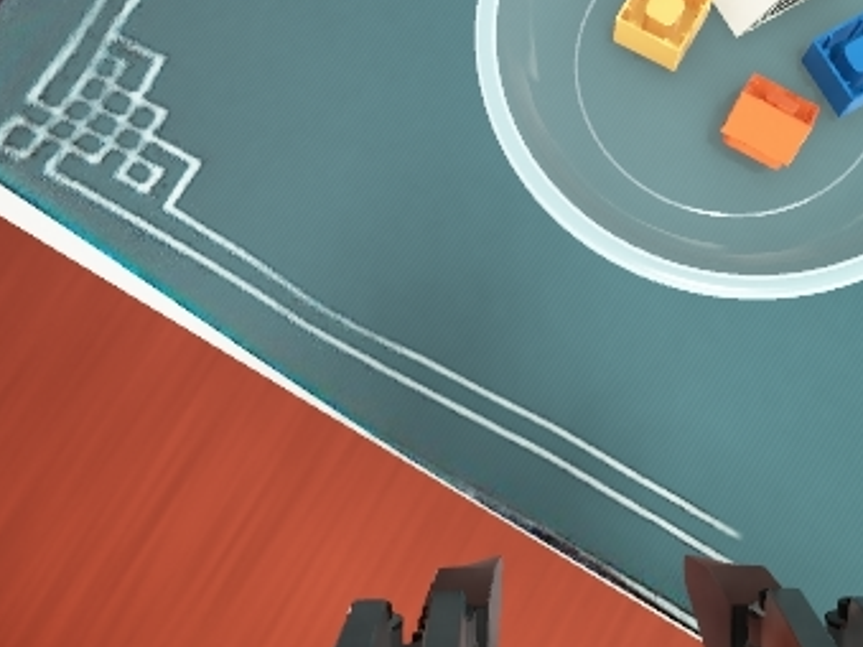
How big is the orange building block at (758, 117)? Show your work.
Real size: about 3.2 cm
Edges: (734, 104), (804, 142)
Apparent size = sqrt((804 - 734)^2 + (142 - 104)^2) = 80 px
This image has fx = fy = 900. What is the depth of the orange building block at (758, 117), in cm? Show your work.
Distance from the camera = focal length * real size / apparent size = 900 * 3.2 / 80 = 36.0 cm
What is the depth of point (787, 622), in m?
0.136
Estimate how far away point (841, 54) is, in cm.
38.9
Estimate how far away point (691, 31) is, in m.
0.389
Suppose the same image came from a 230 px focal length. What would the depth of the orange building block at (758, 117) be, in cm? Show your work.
Distance from the camera = focal length * real size / apparent size = 230 * 3.2 / 80 = 9.2 cm
